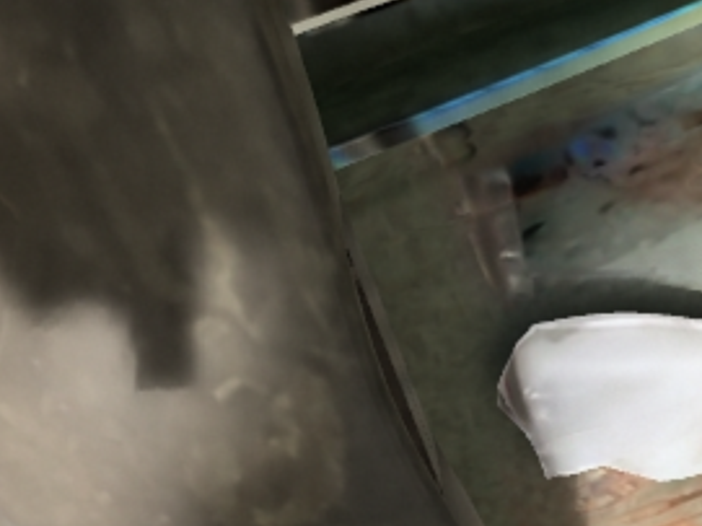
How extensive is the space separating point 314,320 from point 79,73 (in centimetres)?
4.9

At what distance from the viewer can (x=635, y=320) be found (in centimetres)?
25.3

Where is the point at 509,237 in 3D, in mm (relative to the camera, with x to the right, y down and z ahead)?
(39, -6, 254)

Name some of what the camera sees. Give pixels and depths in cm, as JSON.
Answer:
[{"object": "white scrap", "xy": [633, 389], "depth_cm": 26.0}]

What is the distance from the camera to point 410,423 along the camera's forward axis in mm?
171

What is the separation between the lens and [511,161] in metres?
0.245

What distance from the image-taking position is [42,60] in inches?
5.24

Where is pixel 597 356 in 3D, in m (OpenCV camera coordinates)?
(0.060, 0.023, 0.253)

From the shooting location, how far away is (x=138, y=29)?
0.132m

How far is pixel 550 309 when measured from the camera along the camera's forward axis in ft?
0.871

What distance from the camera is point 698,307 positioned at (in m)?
0.268

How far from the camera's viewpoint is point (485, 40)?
0.630 ft
